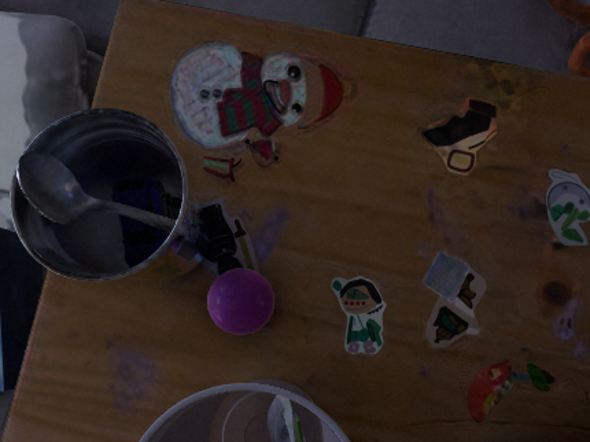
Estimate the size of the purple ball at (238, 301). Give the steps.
Physical size ~ 4.8 cm
Opposite edges: (207, 301), (274, 301)
Apparent size = 274 - 207 = 67 px
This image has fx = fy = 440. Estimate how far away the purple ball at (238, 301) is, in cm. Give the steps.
Distance from the camera = focal length * physical size / apparent size = 440 * 4.8 / 67 = 31.5 cm
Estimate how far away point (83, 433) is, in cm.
34.2
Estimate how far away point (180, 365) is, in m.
0.35
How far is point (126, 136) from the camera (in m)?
0.27
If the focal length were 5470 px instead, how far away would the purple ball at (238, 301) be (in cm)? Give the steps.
Distance from the camera = focal length * physical size / apparent size = 5470 * 4.8 / 67 = 391.9 cm
